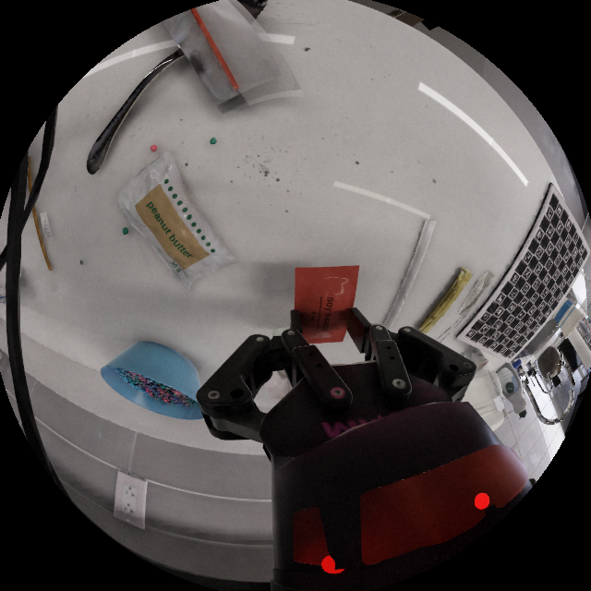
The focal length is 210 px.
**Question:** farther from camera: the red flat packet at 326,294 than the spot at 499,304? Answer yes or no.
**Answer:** No.

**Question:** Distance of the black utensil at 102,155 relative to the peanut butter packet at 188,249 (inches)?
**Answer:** 4.8 inches.

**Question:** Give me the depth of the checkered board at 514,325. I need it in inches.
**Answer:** 8.8 inches.

